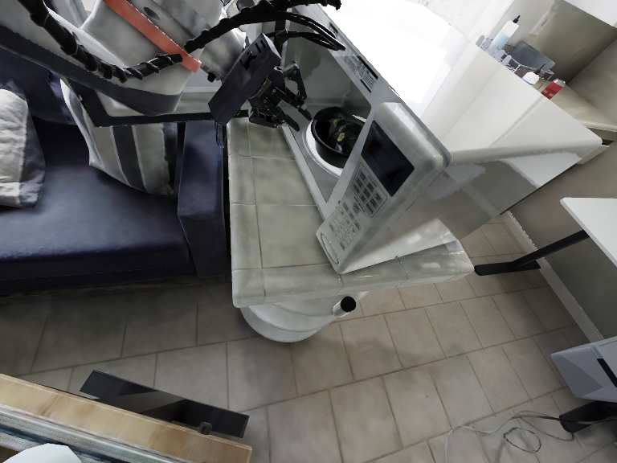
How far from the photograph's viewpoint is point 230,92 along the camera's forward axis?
0.345 metres

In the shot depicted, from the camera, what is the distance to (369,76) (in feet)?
1.072

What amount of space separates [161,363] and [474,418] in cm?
161.8

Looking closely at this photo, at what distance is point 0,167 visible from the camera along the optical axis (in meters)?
0.823

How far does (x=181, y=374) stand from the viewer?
1078 millimetres

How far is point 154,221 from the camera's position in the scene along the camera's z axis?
0.984 meters

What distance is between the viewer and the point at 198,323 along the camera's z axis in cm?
120.0

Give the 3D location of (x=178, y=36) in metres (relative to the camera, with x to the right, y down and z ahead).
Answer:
(-0.136, -0.204, 0.249)

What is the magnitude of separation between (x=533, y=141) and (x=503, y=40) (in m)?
1.610

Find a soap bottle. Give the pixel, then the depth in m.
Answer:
(500,38), 1.332 m

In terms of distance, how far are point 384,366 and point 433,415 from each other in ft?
1.058

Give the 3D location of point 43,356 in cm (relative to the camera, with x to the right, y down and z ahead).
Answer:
(-110.8, 52.3, 99.9)

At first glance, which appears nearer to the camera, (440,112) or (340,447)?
(440,112)

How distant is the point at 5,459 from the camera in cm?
39.3

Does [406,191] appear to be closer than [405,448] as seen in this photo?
Yes

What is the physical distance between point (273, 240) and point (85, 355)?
1.163 m

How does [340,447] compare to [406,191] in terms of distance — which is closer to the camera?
[406,191]

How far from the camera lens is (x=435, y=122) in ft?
0.891
